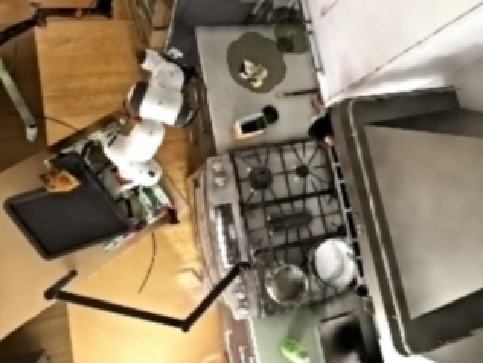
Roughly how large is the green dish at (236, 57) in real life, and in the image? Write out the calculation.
Physical size ≈ 29.5 cm
Edges: (235, 41), (277, 83)
Size in the image = √((277 − 235)² + (83 − 41)²) = 59 px
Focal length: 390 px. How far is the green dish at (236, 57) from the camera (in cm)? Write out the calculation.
Distance = focal length × physical size ÷ size in the image = 390 × 29.5 ÷ 59 = 195.0 cm
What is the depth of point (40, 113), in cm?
253.3
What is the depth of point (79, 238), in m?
1.635
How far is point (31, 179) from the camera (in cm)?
176.8
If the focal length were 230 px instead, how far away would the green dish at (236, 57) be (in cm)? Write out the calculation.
Distance = focal length × physical size ÷ size in the image = 230 × 29.5 ÷ 59 = 115.0 cm
